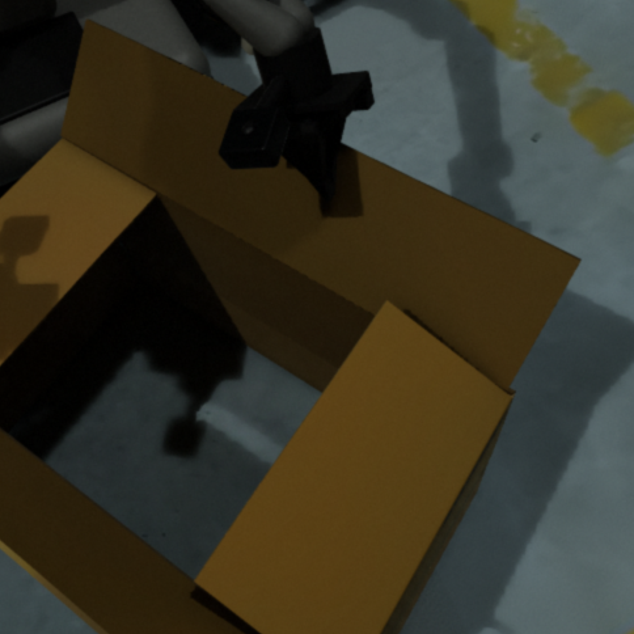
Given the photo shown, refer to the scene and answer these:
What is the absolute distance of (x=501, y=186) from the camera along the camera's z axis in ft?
3.779

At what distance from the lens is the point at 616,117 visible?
119.0 centimetres

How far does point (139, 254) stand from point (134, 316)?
11.1cm

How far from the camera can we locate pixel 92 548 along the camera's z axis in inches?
23.58

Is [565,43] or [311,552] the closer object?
[311,552]

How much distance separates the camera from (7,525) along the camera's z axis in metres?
0.561

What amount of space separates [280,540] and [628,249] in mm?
714

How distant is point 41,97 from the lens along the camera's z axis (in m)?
1.013

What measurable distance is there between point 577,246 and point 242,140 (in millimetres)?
684

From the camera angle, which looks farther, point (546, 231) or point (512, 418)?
point (546, 231)

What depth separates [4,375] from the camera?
97.6 centimetres

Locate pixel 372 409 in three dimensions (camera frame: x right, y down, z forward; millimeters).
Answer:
(44, 71, 644)

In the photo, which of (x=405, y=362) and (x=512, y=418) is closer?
(x=405, y=362)

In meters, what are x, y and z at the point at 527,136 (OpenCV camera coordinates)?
(0.323, -0.277, 1.186)

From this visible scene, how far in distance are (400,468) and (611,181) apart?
694 mm

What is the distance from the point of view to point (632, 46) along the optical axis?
1.248m

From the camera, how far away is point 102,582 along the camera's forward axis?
22.16 inches
